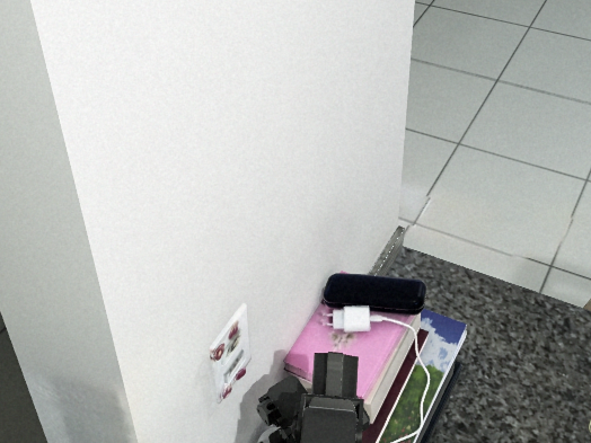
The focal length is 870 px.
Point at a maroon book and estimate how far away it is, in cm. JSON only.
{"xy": [367, 441], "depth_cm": 130.6}
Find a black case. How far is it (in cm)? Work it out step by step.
Position in the image: (388, 293)
Edge pixels: (325, 289), (426, 298)
Apparent size = √((426 - 325)² + (298 - 289)²) = 101 px
True size ≈ 15.9 cm
Depth = focal length × true size / apparent size = 870 × 15.9 / 101 = 137.0 cm
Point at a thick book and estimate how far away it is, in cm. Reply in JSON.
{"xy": [389, 374], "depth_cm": 134.3}
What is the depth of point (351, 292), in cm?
137.9
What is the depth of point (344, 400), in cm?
104.3
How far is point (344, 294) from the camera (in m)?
1.38
